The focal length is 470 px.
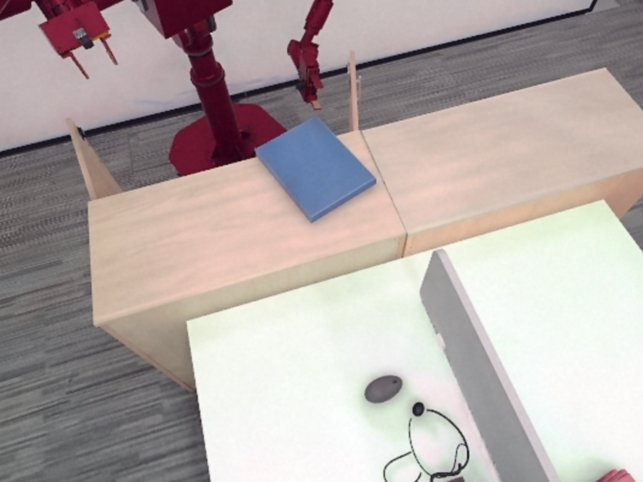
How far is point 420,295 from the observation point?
138.2cm

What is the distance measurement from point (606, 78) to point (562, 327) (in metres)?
0.891

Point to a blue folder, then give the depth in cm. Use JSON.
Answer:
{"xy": [296, 156], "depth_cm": 145.7}

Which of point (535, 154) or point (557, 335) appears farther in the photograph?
point (535, 154)

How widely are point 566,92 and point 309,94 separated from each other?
87.1 cm

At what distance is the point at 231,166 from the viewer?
1497 mm

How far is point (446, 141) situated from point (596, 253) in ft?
1.884

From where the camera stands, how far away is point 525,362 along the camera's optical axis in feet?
4.280

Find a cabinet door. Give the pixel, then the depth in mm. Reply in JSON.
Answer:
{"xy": [92, 176], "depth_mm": 1575}

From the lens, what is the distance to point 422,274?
1.447m

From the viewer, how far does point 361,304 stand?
1.409 meters

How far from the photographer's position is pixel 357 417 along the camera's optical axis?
4.123 feet

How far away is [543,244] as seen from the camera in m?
1.477

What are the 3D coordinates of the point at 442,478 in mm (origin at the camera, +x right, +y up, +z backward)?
(298, -587, -1178)

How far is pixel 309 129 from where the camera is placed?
4.948ft

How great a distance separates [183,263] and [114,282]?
19.7 cm

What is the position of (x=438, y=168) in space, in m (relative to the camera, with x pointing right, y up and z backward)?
(0.362, 0.226, -1.452)

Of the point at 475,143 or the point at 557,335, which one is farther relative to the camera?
the point at 475,143

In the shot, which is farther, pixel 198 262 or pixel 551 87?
pixel 551 87

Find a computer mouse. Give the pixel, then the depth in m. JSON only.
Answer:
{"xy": [384, 389], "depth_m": 1.250}
